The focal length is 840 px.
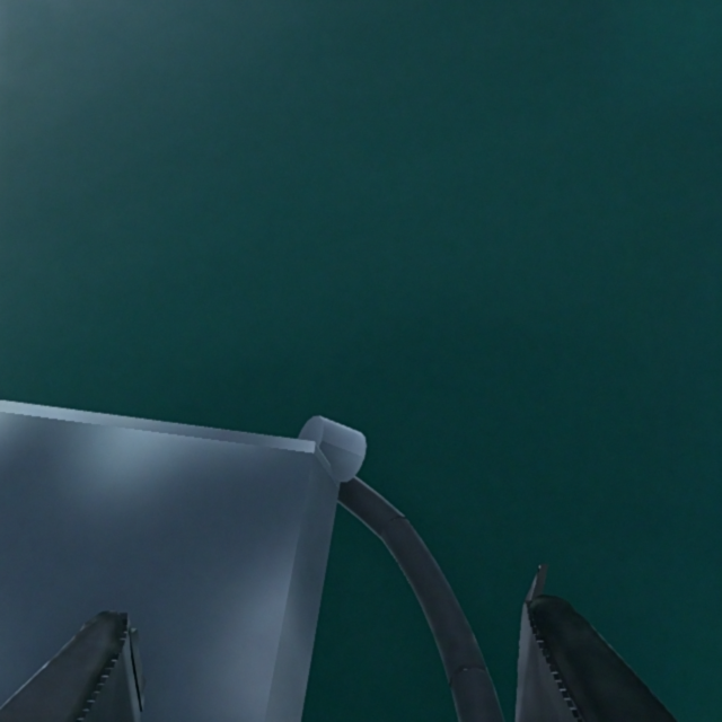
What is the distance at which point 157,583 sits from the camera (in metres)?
0.11

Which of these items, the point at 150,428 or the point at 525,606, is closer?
the point at 525,606

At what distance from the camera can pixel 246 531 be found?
0.379 ft

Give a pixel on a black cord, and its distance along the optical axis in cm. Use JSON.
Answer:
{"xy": [465, 648], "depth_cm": 11.0}

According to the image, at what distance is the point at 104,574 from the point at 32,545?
0.037ft

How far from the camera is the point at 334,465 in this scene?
129 mm

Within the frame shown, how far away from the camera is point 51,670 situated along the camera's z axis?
71 millimetres

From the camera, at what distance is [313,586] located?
122 mm

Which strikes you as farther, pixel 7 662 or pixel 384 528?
pixel 384 528

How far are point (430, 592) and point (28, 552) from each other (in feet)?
0.18

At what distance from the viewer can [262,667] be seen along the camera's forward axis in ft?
0.35

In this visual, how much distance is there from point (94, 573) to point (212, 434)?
0.03 meters

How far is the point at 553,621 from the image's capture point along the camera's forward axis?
7.6cm

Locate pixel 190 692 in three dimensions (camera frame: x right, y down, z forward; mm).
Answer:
(-22, 42, 106)

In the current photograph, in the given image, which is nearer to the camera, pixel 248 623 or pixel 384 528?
pixel 248 623

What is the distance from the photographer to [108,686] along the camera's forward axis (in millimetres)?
72

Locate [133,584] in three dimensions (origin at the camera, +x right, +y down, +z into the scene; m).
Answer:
(-0.030, 0.030, 0.112)
